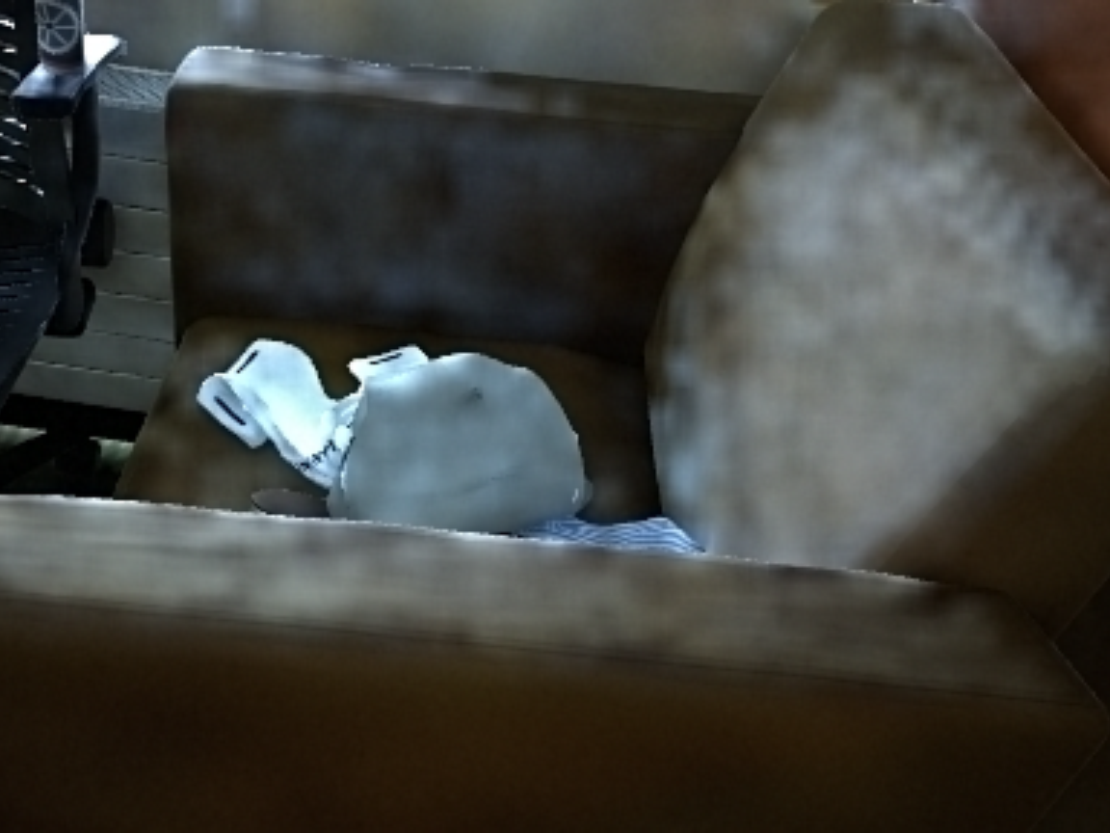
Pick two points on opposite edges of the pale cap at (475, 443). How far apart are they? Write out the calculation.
Actual span ≈ 19.9 cm
Edge pixels: (353, 431), (580, 454)
Span in pixels = √((580 − 353)² + (454 − 431)²) = 228 px
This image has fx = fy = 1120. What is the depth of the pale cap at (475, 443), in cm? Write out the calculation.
Distance = focal length × actual span / span in pixels = 1120 × 19.9 / 228 = 97.8 cm
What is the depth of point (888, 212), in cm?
80.0
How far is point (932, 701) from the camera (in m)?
0.61
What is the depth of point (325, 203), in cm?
115.9
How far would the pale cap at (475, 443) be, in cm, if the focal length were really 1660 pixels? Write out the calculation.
Distance = focal length × actual span / span in pixels = 1660 × 19.9 / 228 = 144.9 cm
